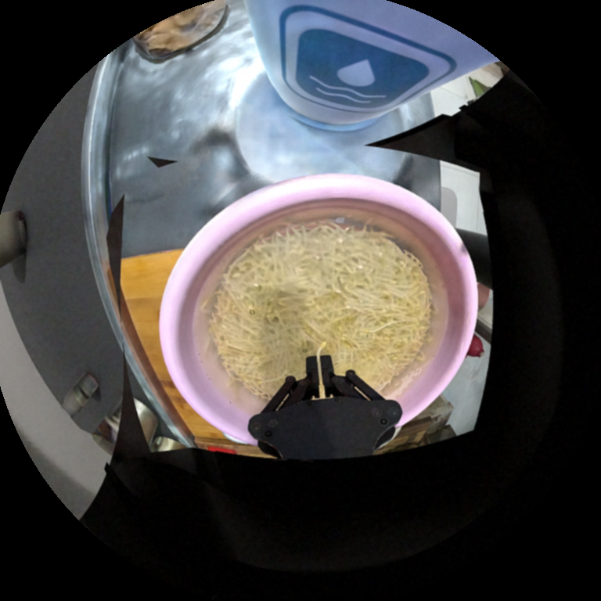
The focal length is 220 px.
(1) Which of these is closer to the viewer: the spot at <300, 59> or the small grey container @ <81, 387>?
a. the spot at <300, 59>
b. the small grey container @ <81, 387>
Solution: a.
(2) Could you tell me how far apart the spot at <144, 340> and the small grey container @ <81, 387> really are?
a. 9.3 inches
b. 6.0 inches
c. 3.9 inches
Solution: a.
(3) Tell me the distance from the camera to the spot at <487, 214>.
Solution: 0.7 inches
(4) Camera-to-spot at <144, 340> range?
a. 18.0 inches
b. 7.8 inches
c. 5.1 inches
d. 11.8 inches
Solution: d.
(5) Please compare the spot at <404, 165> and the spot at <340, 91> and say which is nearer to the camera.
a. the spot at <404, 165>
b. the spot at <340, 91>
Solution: b.
